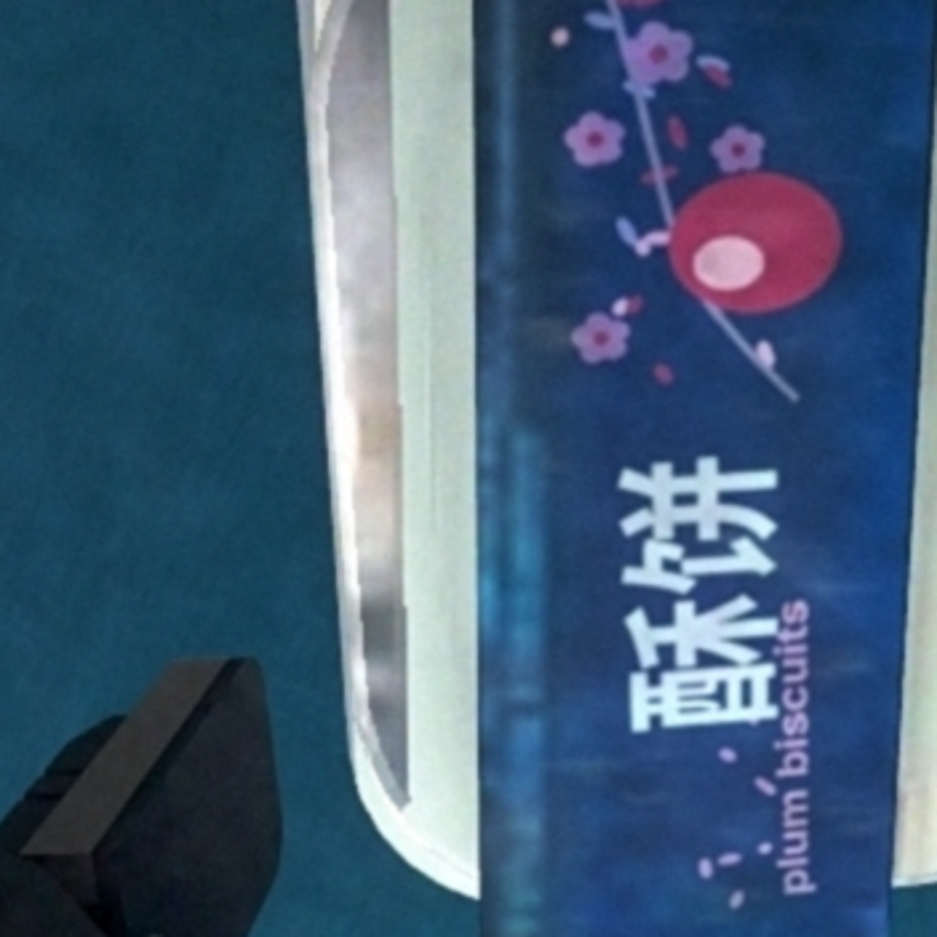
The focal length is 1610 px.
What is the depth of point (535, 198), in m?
0.20
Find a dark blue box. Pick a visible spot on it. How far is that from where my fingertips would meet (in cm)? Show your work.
Where the fingertips would meet: pixel (733, 708), depth ≈ 15.4 cm
Dark blue box: pixel (748, 764), depth ≈ 22.4 cm
Ahead = object depth − fingertip depth = 22.4 − 15.4 = 7.0 cm
Right of the fingertips ≈ 0.4 cm
Down from the fingertips ≈ 1.8 cm
Distance = √(ahead² + right² + down²) = √(7.0² + 0.4² + 1.8²) = 7.2 cm
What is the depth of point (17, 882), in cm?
10.5
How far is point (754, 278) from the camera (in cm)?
20.8
